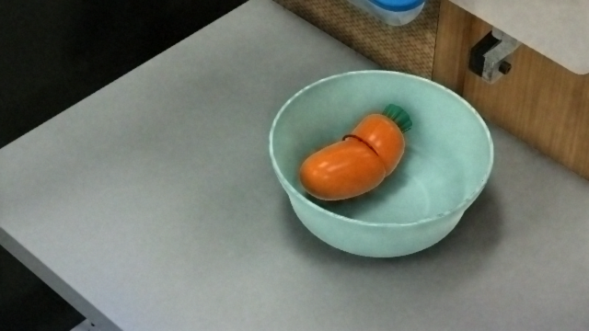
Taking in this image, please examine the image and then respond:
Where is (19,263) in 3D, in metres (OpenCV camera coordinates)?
(-0.229, 0.082, 1.368)

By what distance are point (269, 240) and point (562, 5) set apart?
0.967 feet

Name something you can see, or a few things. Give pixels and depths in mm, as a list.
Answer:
- orange carrot toy (352, 169): 947 mm

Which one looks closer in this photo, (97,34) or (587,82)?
(587,82)

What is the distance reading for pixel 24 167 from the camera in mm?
989

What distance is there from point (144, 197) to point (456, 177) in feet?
0.608

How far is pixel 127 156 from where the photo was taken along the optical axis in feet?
3.274

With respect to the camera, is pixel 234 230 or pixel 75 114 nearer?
pixel 234 230

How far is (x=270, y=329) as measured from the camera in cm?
90.4

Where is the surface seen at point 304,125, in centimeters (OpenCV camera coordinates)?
(0.6, -2.4, 97.5)

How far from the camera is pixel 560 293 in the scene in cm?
92.8

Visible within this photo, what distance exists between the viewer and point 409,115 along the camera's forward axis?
0.990m

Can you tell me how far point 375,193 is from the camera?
3.202ft

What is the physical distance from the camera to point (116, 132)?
1.013 m

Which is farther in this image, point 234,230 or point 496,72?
point 234,230

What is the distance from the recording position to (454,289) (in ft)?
3.046

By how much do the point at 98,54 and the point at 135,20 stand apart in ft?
0.160

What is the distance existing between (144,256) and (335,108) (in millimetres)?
148
